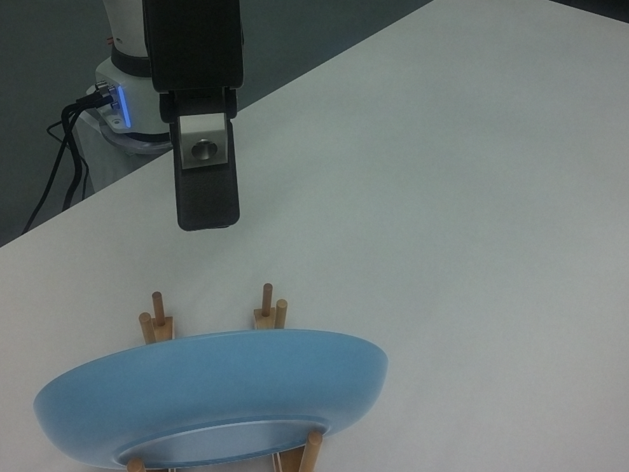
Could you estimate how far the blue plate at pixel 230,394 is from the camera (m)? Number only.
0.215
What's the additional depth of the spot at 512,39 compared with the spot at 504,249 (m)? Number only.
0.403
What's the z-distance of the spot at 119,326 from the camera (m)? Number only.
0.479
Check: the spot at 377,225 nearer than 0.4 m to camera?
No
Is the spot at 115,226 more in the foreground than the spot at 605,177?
Yes
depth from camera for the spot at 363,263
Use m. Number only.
0.564
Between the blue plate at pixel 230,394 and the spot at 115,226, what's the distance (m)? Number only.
0.409
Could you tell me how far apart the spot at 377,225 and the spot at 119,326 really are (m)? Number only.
0.310
